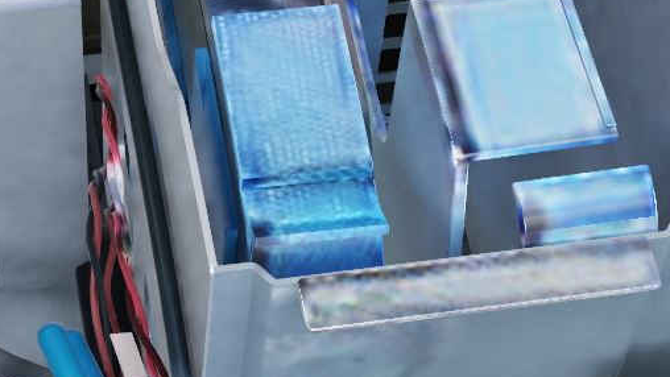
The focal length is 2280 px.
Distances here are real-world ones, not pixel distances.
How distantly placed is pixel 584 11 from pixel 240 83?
0.084 meters

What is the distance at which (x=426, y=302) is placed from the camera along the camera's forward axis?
0.271 metres

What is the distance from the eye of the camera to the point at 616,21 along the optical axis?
338mm

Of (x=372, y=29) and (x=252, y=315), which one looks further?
(x=372, y=29)

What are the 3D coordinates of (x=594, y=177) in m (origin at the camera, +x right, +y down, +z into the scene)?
(0.032, -0.001, 0.279)

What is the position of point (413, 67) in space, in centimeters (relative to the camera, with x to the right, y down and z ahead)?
(1.0, -1.6, 29.8)

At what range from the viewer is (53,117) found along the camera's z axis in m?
0.391

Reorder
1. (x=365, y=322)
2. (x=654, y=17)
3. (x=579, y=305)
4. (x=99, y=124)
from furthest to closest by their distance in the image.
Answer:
(x=99, y=124), (x=654, y=17), (x=579, y=305), (x=365, y=322)

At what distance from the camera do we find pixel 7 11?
0.363 metres

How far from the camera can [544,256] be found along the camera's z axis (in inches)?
10.85

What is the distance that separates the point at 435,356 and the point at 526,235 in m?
0.025

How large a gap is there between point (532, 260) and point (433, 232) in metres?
0.028

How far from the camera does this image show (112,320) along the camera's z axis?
35.1cm

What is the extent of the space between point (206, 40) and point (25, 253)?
13.4cm

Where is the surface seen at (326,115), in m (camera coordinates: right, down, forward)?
(-0.001, -0.009, 0.287)

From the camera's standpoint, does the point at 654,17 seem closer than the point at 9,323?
Yes

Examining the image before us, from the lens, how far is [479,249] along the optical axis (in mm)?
447

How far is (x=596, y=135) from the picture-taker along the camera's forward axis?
285 mm

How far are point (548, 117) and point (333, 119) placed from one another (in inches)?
1.06

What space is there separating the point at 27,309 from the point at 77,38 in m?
0.080

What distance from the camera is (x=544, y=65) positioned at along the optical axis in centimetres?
29.1

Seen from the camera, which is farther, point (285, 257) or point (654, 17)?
point (654, 17)

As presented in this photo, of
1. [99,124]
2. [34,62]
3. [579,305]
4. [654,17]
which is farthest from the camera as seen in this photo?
[99,124]
